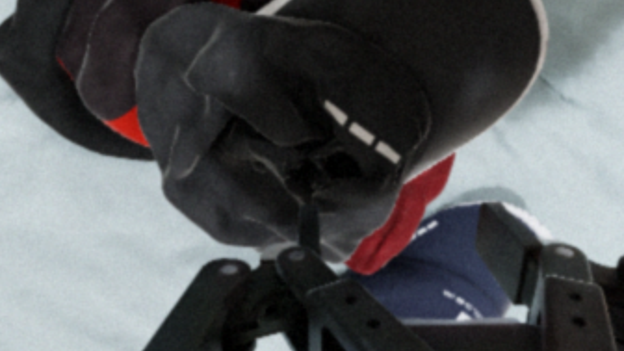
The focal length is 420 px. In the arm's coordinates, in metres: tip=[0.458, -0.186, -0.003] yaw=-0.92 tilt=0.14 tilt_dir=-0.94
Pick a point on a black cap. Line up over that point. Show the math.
Black cap: pixel (212, 80)
Where the gripper would land: (368, 185)
Offset right in the picture ≈ -0.072 m
Offset up in the picture ≈ 0.049 m
Picture right, in the arm's axes = (cos(yaw), sin(yaw)) = (cos(-0.92), sin(-0.92)) = (0.606, -0.796)
Picture up, in the arm's axes = (-sin(yaw), cos(yaw)) = (0.796, 0.606)
Move = offset right × picture right + offset up × picture up = -0.072 × (0.606, -0.796) + 0.049 × (0.796, 0.606) = (-0.005, 0.087) m
Target = tip + move = (0.458, -0.186) + (-0.005, 0.087) = (0.453, -0.099) m
Length of the move = √((-0.005)² + 0.087²) = 0.087 m
Already lined up (within 0.02 m)? 0.087 ≥ 0.02, so no
